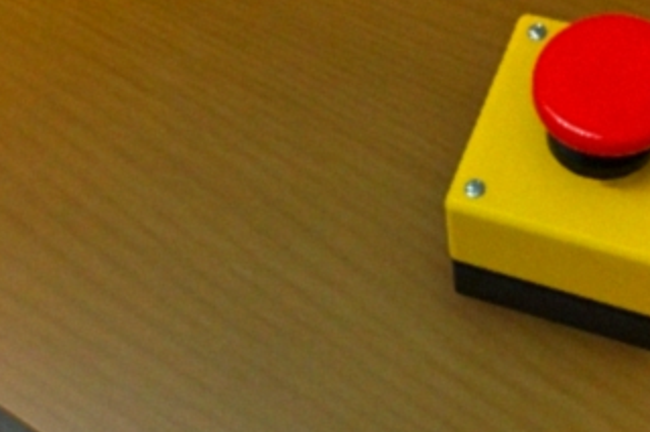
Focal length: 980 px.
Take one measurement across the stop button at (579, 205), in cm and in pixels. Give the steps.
Real size ≈ 9.4 cm
Endpoints: (545, 320), (637, 17)
Apparent size = sqrt((637 - 545)^2 + (320 - 17)^2) = 317 px
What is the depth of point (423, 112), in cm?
34.4
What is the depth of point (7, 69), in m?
0.376
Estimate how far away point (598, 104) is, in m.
0.237
